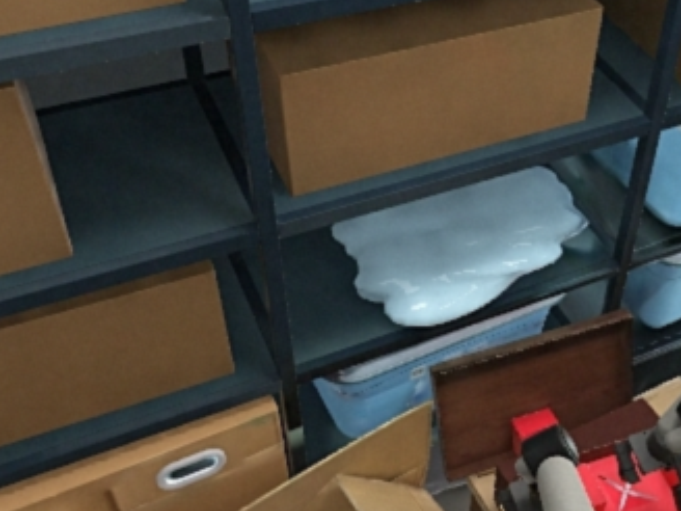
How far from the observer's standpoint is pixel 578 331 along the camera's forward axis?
5.549ft

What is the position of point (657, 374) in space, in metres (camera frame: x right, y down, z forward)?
(0.730, 0.277, 2.072)

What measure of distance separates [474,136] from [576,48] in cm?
19.6

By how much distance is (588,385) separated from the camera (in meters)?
1.797

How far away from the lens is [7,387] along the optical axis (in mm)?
1378

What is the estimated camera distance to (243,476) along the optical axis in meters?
1.600

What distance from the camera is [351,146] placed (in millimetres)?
1299

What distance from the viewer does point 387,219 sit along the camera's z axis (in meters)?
1.636

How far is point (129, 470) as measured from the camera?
1470 mm

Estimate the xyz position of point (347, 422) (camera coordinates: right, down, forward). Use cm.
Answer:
(2.0, 30.6, 174.0)

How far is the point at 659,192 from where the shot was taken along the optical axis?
5.530 ft

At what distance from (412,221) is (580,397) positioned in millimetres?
520

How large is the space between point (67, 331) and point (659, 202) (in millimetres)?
1046

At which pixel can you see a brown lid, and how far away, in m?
(528,374), 1.747 m
